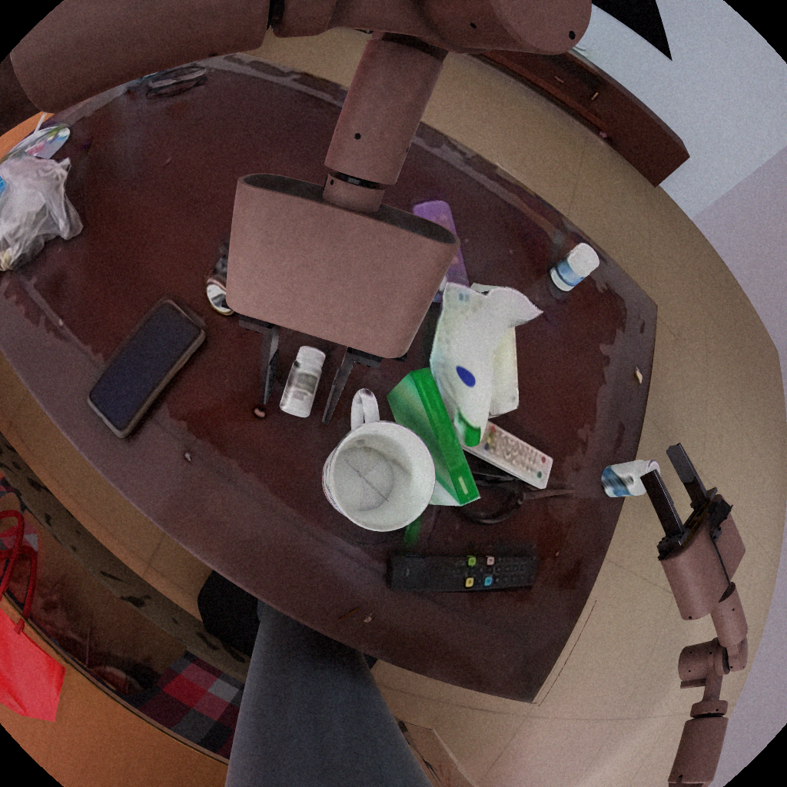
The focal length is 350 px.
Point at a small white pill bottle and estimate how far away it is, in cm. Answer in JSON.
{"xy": [297, 380], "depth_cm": 32.3}
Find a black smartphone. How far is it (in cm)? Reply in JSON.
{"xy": [131, 374], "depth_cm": 29.9}
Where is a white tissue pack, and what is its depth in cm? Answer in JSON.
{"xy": [466, 361], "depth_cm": 34.8}
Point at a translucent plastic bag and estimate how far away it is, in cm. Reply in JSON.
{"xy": [50, 211], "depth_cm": 26.5}
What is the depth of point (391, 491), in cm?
35.1
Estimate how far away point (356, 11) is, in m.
0.085
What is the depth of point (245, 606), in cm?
65.0
